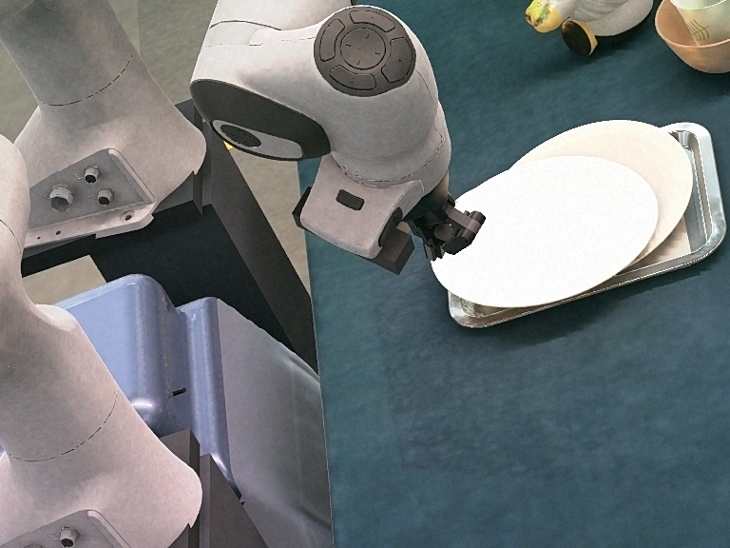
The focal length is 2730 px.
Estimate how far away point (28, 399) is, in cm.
223.3
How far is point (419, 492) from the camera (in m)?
2.31
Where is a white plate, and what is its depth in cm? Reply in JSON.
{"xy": [554, 211], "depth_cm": 248.1}
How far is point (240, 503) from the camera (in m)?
2.50
